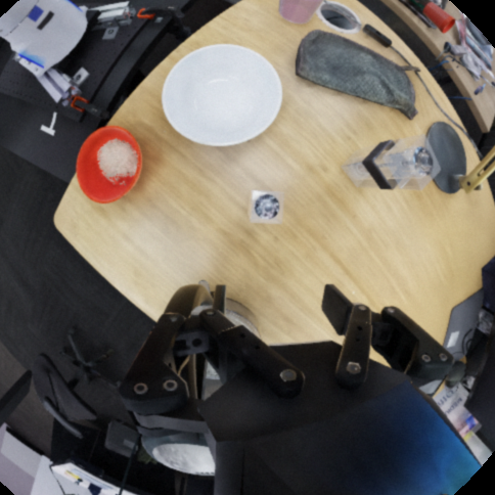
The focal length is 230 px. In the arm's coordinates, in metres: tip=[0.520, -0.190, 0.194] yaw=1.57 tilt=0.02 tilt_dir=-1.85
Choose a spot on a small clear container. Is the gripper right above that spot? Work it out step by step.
Small clear container: at (270, 210)
Going straight down, the gripper lands at: (256, 240)
Error right in the image ≈ 0.006 m
Error up in the image ≈ 0.054 m
Image right, in the arm's axes = (cos(yaw), sin(yaw)) = (cos(1.57), sin(1.57)) = (0.001, 1.000)
Image up, in the arm's axes = (-sin(yaw), cos(yaw)) = (-1.000, 0.001)
Move = error right × image right + error up × image up = 0.006 × (0.001, 1.000) + 0.054 × (-1.000, 0.001) = (-0.054, 0.006) m
Goal = tip + move = (0.520, -0.190) + (-0.054, 0.006) = (0.466, -0.184) m
Length of the move = √((-0.054)² + 0.006²) = 0.054 m
Lined up (within 0.02 m)? 0.054 ≥ 0.02, so no
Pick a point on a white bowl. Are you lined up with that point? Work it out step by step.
White bowl: at (213, 86)
Going straight down, the gripper lands at: (256, 240)
Error right in the image ≈ -0.068 m
Error up in the image ≈ 0.237 m
Image right, in the arm's axes = (cos(yaw), sin(yaw)) = (cos(1.57), sin(1.57)) = (0.001, 1.000)
Image up, in the arm's axes = (-sin(yaw), cos(yaw)) = (-1.000, 0.001)
Move = error right × image right + error up × image up = -0.068 × (0.001, 1.000) + 0.237 × (-1.000, 0.001) = (-0.237, -0.068) m
Goal = tip + move = (0.520, -0.190) + (-0.237, -0.068) = (0.283, -0.258) m
Length of the move = √((-0.237)² + (-0.068)²) = 0.247 m
Lined up (within 0.02 m)? 0.247 ≥ 0.02, so no
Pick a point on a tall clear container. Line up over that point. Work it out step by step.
Tall clear container: at (409, 168)
Going straight down, the gripper lands at: (256, 240)
Error right in the image ≈ 0.138 m
Error up in the image ≈ 0.111 m
Image right, in the arm's axes = (cos(yaw), sin(yaw)) = (cos(1.57), sin(1.57)) = (0.001, 1.000)
Image up, in the arm's axes = (-sin(yaw), cos(yaw)) = (-1.000, 0.001)
Move = error right × image right + error up × image up = 0.138 × (0.001, 1.000) + 0.111 × (-1.000, 0.001) = (-0.111, 0.138) m
Goal = tip + move = (0.520, -0.190) + (-0.111, 0.138) = (0.409, -0.052) m
Length of the move = √((-0.111)² + 0.138²) = 0.177 m
Lined up to begin with (within 0.02 m)? 0.177 ≥ 0.02, so no
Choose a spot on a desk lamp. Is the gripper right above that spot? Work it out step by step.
Desk lamp: at (447, 181)
Going straight down, the gripper lands at: (256, 240)
Error right in the image ≈ 0.385 m
Error up in the image ≈ 0.135 m
Image right, in the arm's axes = (cos(yaw), sin(yaw)) = (cos(1.57), sin(1.57)) = (0.001, 1.000)
Image up, in the arm's axes = (-sin(yaw), cos(yaw)) = (-1.000, 0.001)
Move = error right × image right + error up × image up = 0.385 × (0.001, 1.000) + 0.135 × (-1.000, 0.001) = (-0.135, 0.385) m
Goal = tip + move = (0.520, -0.190) + (-0.135, 0.385) = (0.385, 0.195) m
Length of the move = √((-0.135)² + 0.385²) = 0.408 m
Lined up (within 0.02 m)? 0.408 ≥ 0.02, so no
